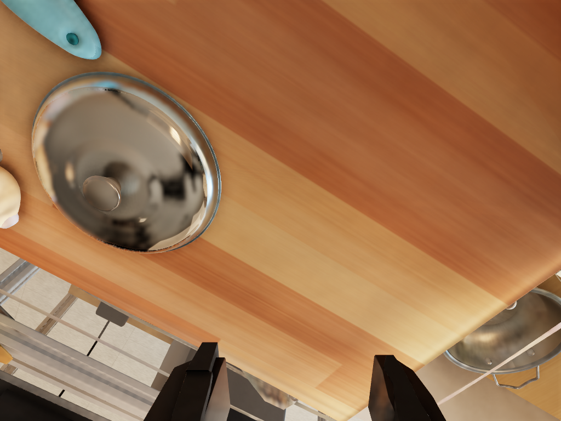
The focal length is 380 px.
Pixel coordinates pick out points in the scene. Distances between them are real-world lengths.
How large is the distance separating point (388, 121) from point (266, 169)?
0.180 ft

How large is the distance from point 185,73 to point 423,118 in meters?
0.10

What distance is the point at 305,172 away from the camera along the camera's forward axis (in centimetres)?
16.5

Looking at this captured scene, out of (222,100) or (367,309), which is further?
(367,309)

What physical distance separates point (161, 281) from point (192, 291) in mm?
18

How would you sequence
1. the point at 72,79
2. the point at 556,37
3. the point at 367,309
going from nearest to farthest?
the point at 556,37
the point at 72,79
the point at 367,309

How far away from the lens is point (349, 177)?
16.4 centimetres

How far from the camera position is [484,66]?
0.14m

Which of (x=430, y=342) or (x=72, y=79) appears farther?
(x=430, y=342)

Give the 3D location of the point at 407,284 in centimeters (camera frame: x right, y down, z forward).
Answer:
(6.3, 3.7, 18.8)

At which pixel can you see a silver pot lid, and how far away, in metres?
(102, 172), 0.163 metres

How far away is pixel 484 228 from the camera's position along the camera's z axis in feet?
0.55

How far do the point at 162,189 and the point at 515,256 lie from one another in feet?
0.53

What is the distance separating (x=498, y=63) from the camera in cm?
13.4

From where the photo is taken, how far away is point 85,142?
0.16 meters

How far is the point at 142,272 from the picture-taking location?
20.8 cm

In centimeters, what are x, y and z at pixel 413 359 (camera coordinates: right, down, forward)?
(7.5, 8.4, 21.3)

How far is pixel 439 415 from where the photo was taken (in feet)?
0.32
